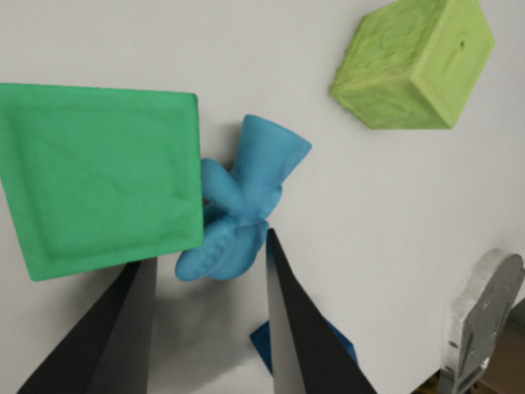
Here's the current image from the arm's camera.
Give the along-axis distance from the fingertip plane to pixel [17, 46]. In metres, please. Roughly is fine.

0.03 m.

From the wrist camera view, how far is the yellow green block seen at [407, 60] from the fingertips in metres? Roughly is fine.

0.13 m.

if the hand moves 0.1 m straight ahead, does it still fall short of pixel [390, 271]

Nope.

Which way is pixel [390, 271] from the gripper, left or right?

Right.

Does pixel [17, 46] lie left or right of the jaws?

Left.

